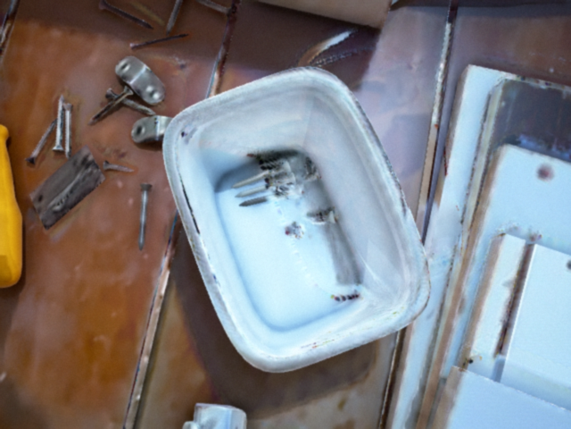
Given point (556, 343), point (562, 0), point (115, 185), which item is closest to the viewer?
point (556, 343)

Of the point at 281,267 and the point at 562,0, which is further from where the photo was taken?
the point at 562,0

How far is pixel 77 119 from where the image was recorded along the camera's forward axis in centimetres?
31.4

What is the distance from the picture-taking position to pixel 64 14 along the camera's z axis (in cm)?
32.6

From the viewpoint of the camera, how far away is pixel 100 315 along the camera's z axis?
29.4 cm

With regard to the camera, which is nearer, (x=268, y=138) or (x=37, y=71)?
(x=268, y=138)

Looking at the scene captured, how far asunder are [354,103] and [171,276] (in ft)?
0.47

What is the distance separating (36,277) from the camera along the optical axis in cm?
29.7

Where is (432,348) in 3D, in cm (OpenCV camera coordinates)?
(7.6, 6.9, 27.6)

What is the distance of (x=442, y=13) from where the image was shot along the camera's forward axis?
1.081 feet

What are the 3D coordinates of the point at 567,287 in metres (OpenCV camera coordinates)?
(0.125, 0.032, 0.236)

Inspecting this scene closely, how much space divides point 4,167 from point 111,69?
8.4cm

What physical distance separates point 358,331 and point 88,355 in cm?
15.7

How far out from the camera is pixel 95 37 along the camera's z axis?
32.3 cm

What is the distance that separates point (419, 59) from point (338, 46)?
0.05m

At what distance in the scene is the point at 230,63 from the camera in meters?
0.32

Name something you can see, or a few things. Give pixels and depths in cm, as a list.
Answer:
- dark headed screw [45, 138]: 30.9 cm
- dark plate [54, 206]: 29.8 cm
- silver bracket [131, 69]: 31.2 cm

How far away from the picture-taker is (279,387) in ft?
0.94
